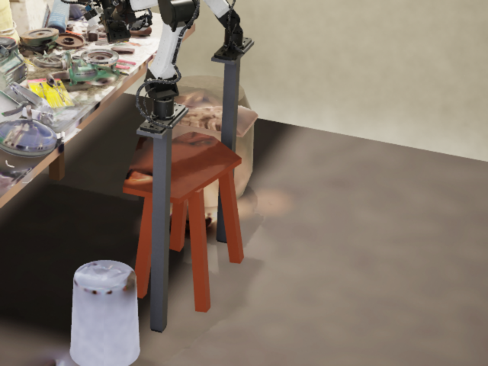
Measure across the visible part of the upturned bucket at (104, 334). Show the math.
Actual size ≈ 19.9 cm
Edges: (72, 313), (138, 313)
Size in the image = 138 − 72 = 66 px
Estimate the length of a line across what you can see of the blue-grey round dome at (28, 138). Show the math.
Actual size ≈ 14.8 cm
Edges: (28, 105), (28, 157)
Size in the image = 157 − 105 = 52 px
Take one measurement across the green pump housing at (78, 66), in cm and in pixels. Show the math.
Actual size ≈ 22.8 cm
Edges: (42, 68), (114, 66)
Size in the image = √((114 − 42)² + (68 − 66)²) = 72 px
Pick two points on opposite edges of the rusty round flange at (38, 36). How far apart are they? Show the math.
Actual size ≈ 12.2 cm
Edges: (21, 36), (58, 36)
Size in the image = 58 − 21 = 37 px
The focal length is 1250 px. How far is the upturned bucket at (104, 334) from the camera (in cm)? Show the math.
Distance = focal length × actual size / size in the image = 1250 × 19.9 / 66 = 376.9 cm
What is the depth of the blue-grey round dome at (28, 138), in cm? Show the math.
Distance = focal length × actual size / size in the image = 1250 × 14.8 / 52 = 355.8 cm
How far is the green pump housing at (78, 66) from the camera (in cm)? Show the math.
Distance = focal length × actual size / size in the image = 1250 × 22.8 / 72 = 395.8 cm
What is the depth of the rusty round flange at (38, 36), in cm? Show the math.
Distance = focal length × actual size / size in the image = 1250 × 12.2 / 37 = 412.2 cm
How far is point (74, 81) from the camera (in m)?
3.892
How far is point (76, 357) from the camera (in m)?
3.858
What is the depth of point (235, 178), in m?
4.667
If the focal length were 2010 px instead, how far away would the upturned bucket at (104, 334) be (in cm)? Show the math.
Distance = focal length × actual size / size in the image = 2010 × 19.9 / 66 = 606.0 cm
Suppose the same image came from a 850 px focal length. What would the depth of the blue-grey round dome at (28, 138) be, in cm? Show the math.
Distance = focal length × actual size / size in the image = 850 × 14.8 / 52 = 241.9 cm
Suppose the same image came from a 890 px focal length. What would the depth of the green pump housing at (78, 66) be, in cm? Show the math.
Distance = focal length × actual size / size in the image = 890 × 22.8 / 72 = 281.8 cm
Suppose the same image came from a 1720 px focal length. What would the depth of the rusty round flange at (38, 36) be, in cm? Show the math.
Distance = focal length × actual size / size in the image = 1720 × 12.2 / 37 = 567.1 cm
